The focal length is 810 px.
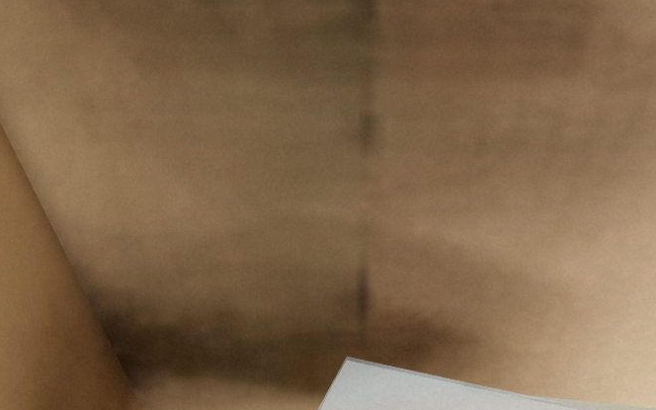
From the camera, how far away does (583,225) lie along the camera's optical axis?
0.17 meters

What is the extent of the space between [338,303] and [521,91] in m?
0.08

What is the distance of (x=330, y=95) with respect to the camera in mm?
146

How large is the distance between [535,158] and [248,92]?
56 millimetres

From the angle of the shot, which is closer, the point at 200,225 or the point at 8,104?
the point at 8,104

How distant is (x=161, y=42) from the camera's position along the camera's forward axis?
0.14 metres

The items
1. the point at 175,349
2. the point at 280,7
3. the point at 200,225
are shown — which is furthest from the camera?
the point at 175,349

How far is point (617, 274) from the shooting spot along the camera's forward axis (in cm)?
18.3

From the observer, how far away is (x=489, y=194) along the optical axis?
0.16 meters

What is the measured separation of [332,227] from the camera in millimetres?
175

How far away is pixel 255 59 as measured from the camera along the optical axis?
0.14m

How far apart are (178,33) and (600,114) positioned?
0.08 meters

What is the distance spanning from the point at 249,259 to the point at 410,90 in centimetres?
6.2

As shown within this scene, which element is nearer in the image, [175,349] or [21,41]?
[21,41]

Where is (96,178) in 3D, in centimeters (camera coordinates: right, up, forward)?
(-4.5, 0.5, 16.7)

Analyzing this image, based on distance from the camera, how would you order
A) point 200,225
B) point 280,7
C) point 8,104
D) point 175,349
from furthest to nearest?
point 175,349
point 200,225
point 8,104
point 280,7

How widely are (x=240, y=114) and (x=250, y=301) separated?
63mm

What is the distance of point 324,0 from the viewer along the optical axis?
13.0 centimetres

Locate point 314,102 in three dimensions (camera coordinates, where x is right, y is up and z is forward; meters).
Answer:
(-0.002, 0.018, 0.147)

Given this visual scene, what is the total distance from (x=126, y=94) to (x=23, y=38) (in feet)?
0.06

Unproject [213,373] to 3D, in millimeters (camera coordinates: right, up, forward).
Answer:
(-31, -47, 229)

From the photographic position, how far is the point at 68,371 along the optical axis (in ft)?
0.62
